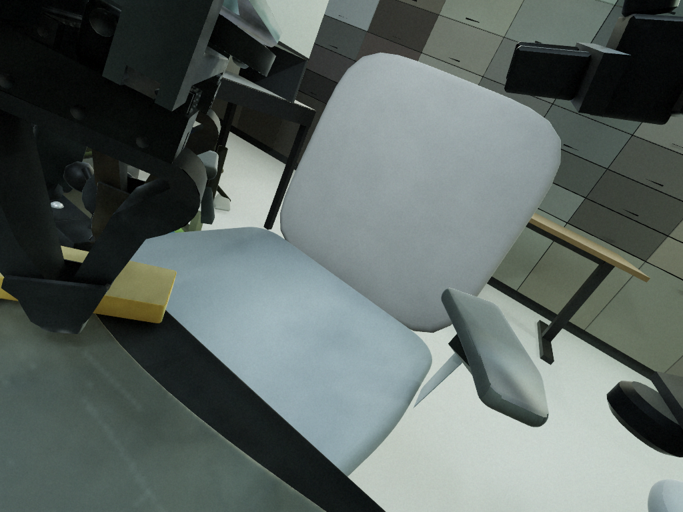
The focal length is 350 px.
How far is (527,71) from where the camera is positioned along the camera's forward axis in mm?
197

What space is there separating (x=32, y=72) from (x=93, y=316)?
0.103 meters

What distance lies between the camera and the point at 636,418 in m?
0.250

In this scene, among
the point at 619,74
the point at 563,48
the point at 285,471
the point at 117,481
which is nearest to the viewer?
the point at 117,481

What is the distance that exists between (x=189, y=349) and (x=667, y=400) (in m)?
0.341

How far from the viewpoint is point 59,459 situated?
0.314 ft

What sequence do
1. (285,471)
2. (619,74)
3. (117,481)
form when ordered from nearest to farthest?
(117,481), (285,471), (619,74)

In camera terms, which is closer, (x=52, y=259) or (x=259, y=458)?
(x=52, y=259)

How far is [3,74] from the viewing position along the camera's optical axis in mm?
64

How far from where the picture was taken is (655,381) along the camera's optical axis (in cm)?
28.8

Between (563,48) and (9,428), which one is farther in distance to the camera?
(563,48)

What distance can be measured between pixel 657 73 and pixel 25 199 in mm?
280

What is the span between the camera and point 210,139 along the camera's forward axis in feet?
0.523

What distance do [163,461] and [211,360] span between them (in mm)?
46

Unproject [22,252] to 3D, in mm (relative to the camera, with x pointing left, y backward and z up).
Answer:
(80, -86, 1)

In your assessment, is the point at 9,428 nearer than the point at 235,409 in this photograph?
Yes

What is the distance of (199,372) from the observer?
0.459 ft

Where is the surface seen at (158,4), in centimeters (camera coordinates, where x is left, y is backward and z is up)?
(2.7, -5.0, 3.6)

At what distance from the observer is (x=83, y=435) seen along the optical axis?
0.103 meters

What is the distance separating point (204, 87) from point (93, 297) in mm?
98

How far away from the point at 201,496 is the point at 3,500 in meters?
0.046

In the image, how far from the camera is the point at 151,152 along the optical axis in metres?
0.076

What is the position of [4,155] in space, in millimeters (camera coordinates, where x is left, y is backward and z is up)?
(75, -77, 22)
